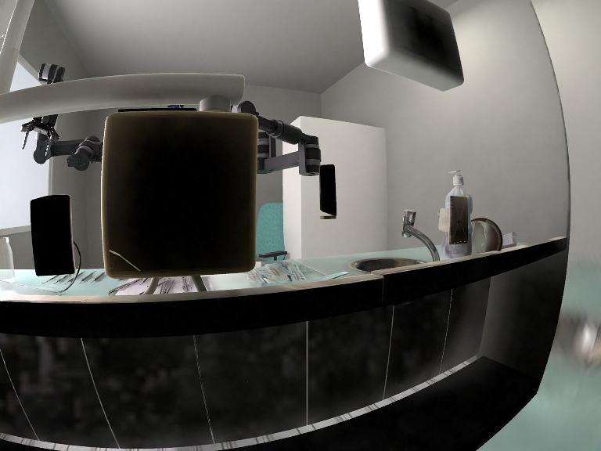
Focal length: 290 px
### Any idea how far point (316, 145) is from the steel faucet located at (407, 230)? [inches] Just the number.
19.3

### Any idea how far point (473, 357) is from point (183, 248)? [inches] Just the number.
78.8

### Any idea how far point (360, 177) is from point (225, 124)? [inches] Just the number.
81.8

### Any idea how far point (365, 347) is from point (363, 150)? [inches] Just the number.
68.0

